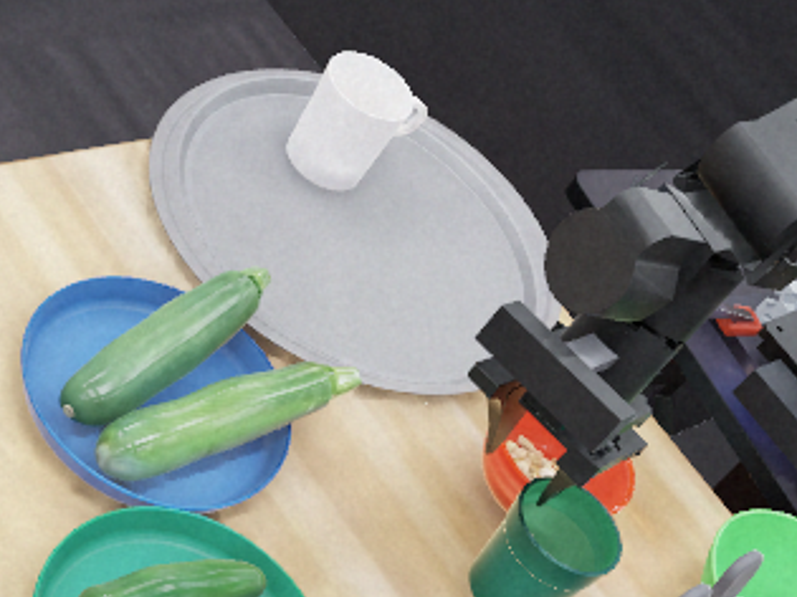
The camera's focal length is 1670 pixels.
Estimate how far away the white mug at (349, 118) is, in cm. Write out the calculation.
Physical size ≈ 10.6 cm
Opposite edges: (298, 170), (395, 73)
Size in the image = √((395 - 298)² + (170 - 73)²) = 137 px
Distance = focal length · physical size / size in the image = 1670 · 10.6 / 137 = 129.2 cm
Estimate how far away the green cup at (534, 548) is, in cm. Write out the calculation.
Physical size ≈ 6.5 cm
Opposite edges: (504, 518), (579, 592)
Size in the image = √((579 - 504)² + (592 - 518)²) = 105 px
Distance = focal length · physical size / size in the image = 1670 · 6.5 / 105 = 103.4 cm
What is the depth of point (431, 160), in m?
1.389
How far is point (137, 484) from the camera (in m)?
1.032
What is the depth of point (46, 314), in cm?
107.4
